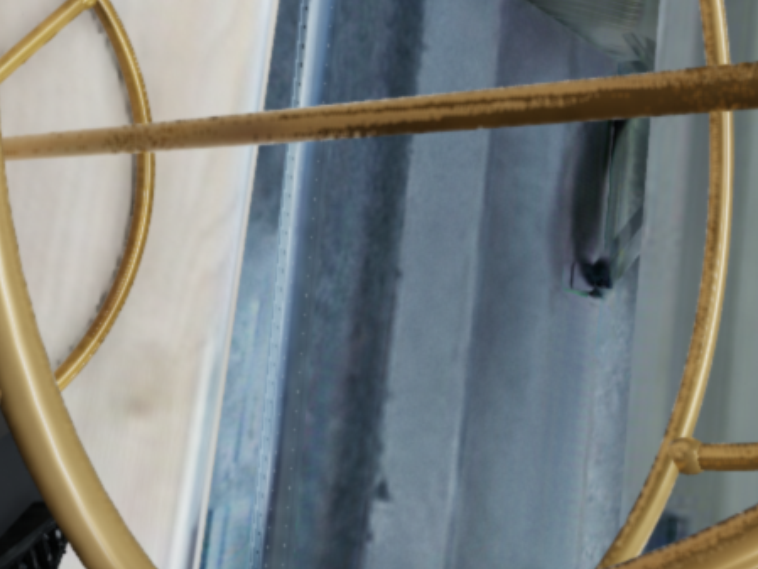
point (189, 352) or point (88, 341) closer to fingers
point (88, 341)
